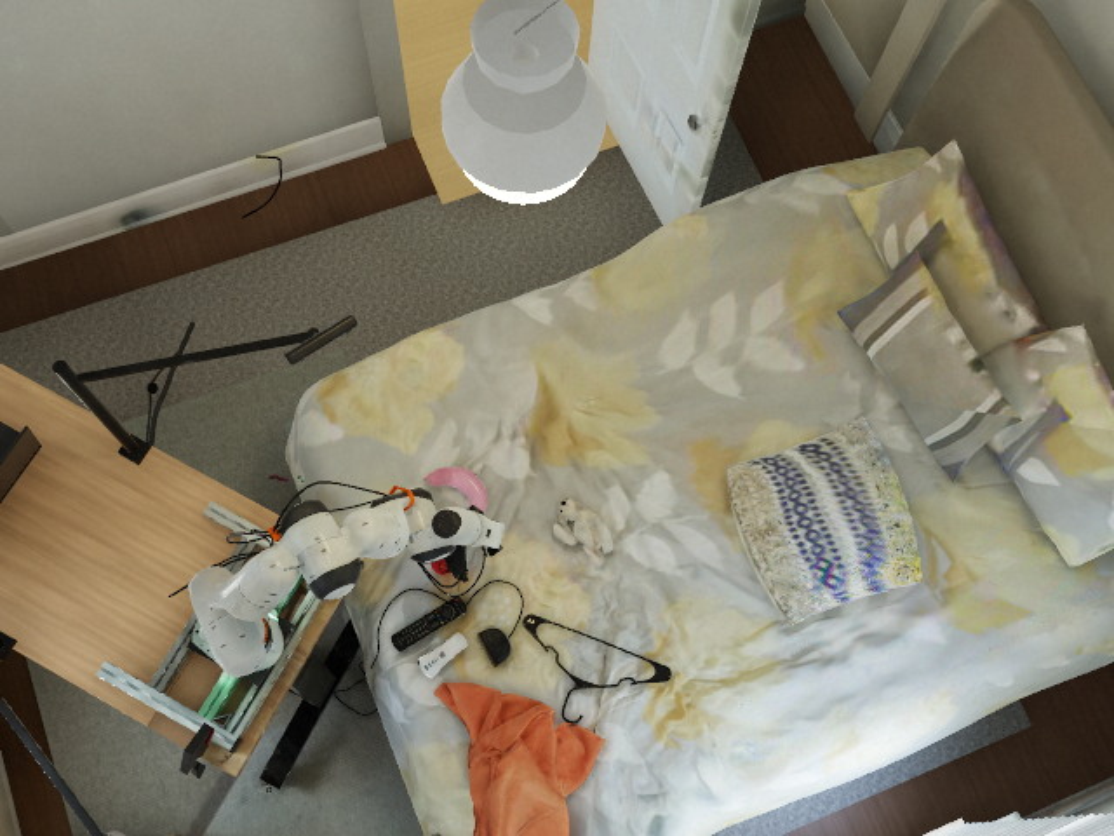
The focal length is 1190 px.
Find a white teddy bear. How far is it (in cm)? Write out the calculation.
Position in the image: (585, 535)
Opposite edges: (558, 513), (610, 550)
Apparent size = √((610 − 558)² + (550 − 513)²) = 64 px
Real size ≈ 17.7 cm
Depth = focal length × real size / apparent size = 1190 × 17.7 / 64 = 329.1 cm
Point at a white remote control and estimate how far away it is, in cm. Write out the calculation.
Position in the image: (437, 655)
Opposite edges: (423, 670), (462, 634)
Apparent size = √((462 − 423)² + (670 − 634)²) = 53 px
Real size ≈ 13.8 cm
Depth = focal length × real size / apparent size = 1190 × 13.8 / 53 = 309.8 cm
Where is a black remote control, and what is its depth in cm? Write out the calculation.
Position in the image: (437, 620)
Opposite edges: (393, 645), (463, 602)
Apparent size = √((463 − 393)² + (645 − 602)²) = 82 px
Real size ≈ 21.3 cm
Depth = focal length × real size / apparent size = 1190 × 21.3 / 82 = 309.1 cm
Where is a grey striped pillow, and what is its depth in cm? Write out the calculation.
Position in the image: (905, 303)
Opposite edges: (879, 285), (985, 442)
Apparent size = √((985 − 879)² + (442 − 285)²) = 189 px
Real size ≈ 53.2 cm
Depth = focal length × real size / apparent size = 1190 × 53.2 / 189 = 335.0 cm
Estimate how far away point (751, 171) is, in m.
4.390
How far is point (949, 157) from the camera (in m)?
3.401
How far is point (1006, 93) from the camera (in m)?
3.290
